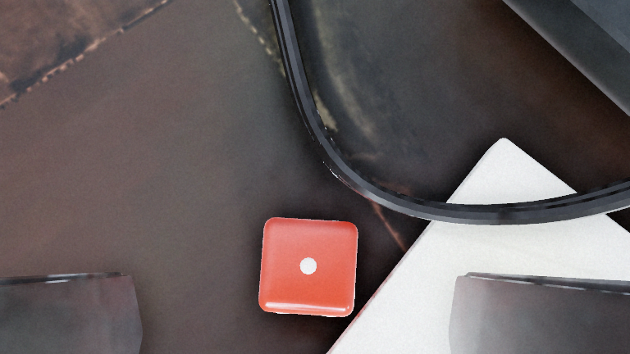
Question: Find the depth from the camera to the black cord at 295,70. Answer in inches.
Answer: roughly 5.2 in

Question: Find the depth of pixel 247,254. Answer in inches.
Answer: roughly 5.2 in

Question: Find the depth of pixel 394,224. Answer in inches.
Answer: roughly 5.2 in

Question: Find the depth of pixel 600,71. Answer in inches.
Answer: roughly 4.8 in

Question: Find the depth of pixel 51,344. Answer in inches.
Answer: roughly 2.8 in

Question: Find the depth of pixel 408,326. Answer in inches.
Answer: roughly 4.8 in

